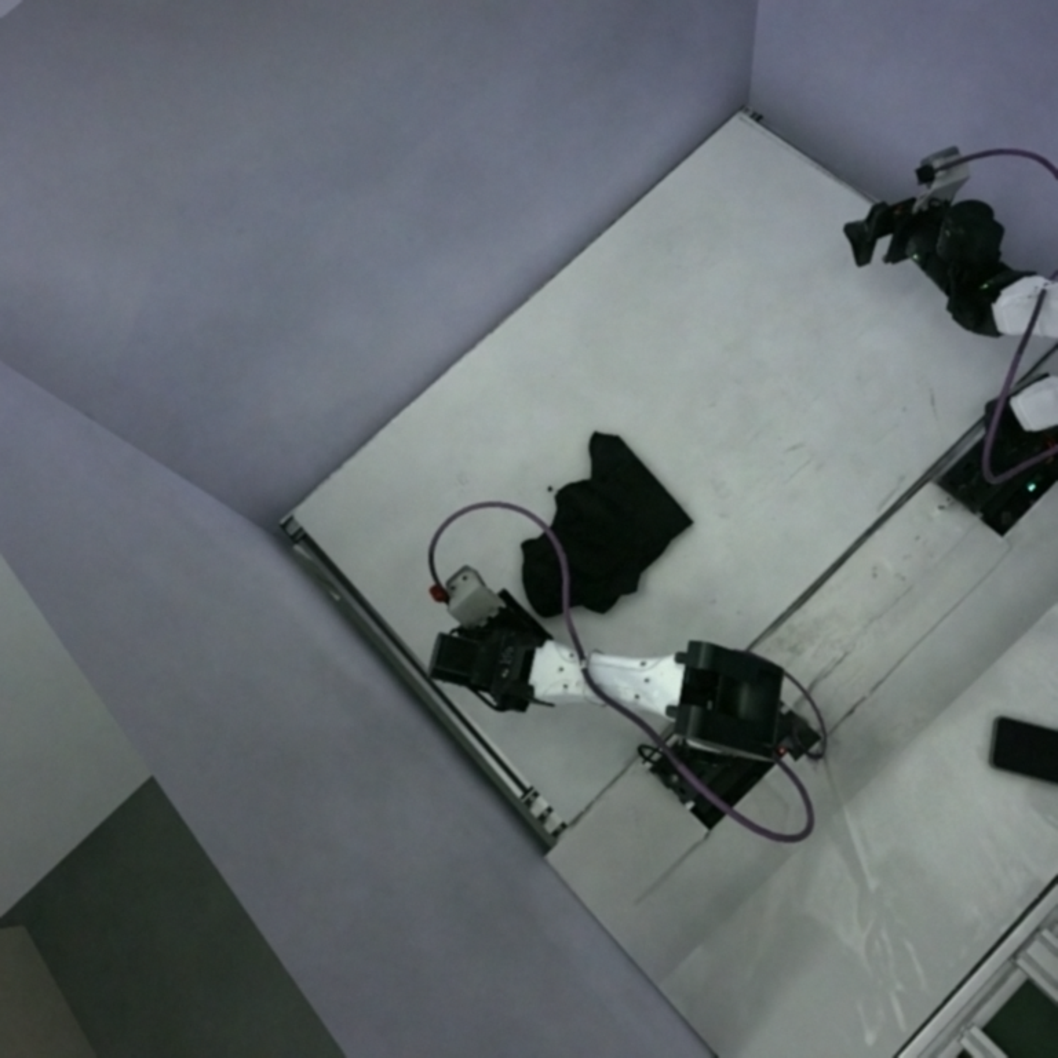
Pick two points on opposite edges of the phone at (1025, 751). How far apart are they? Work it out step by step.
True size ≈ 7.5 cm
Edges: (1019, 776), (1033, 723)
Apparent size = √((1033 - 1019)² + (776 - 723)²) = 55 px
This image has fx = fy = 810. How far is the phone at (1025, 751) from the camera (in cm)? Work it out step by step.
Depth = focal length × true size / apparent size = 810 × 7.5 / 55 = 110.5 cm
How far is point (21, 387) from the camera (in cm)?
85.7
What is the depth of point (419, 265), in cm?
123.6
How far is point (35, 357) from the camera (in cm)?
89.8
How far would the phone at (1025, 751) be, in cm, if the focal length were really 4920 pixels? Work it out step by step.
Depth = focal length × true size / apparent size = 4920 × 7.5 / 55 = 670.9 cm
